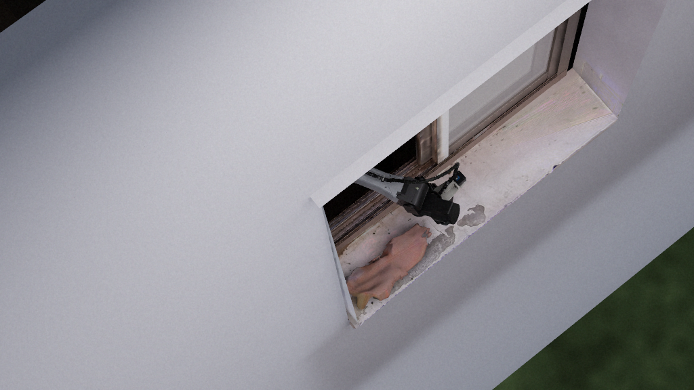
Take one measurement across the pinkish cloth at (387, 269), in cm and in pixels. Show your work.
Real size ≈ 27.7 cm
Edge pixels: (355, 296), (431, 234)
Size in pixels = sqrt((431 - 355)^2 + (296 - 234)^2) = 98 px
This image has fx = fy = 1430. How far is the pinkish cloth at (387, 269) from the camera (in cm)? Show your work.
Depth = focal length * real size / size in pixels = 1430 * 27.7 / 98 = 404.2 cm
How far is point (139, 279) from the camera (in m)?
2.542
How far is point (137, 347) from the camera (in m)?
2.857
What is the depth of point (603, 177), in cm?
480.7
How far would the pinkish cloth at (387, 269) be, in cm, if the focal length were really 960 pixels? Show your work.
Depth = focal length * real size / size in pixels = 960 * 27.7 / 98 = 271.3 cm
